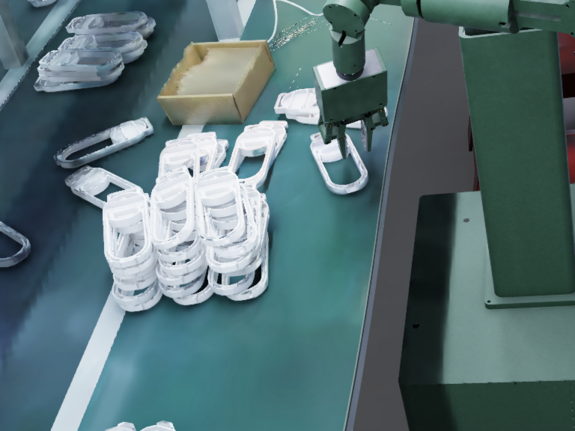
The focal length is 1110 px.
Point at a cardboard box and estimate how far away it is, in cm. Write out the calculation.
Location: (231, 84)
Opposite edges: (165, 83), (269, 82)
Span in the image = √((269 − 165)² + (83 − 82)²) = 104 px
True span ≈ 18.1 cm
Distance from the camera = focal length × true span / span in the image = 1110 × 18.1 / 104 = 193.2 cm
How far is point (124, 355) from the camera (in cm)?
145.0
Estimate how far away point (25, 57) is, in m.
2.231
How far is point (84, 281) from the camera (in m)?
1.607
